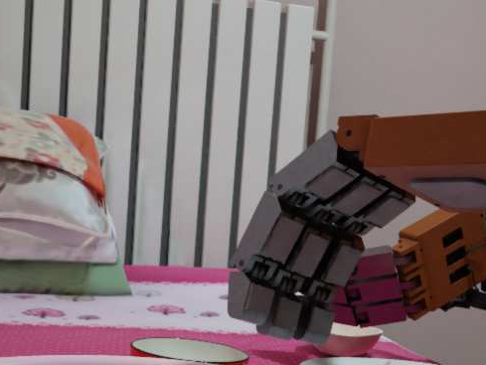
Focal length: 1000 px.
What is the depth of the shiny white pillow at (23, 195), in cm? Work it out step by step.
True span ~ 10.9 cm
Edge pixels: (20, 221), (28, 161)
Span in pixels = sqrt((28 - 20)**2 + (221 - 161)**2) = 61 px
Depth = focal length * true span / span in pixels = 1000 * 10.9 / 61 = 178.7 cm
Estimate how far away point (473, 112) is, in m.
0.64
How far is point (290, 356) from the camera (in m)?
1.45
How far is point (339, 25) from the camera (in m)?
2.45
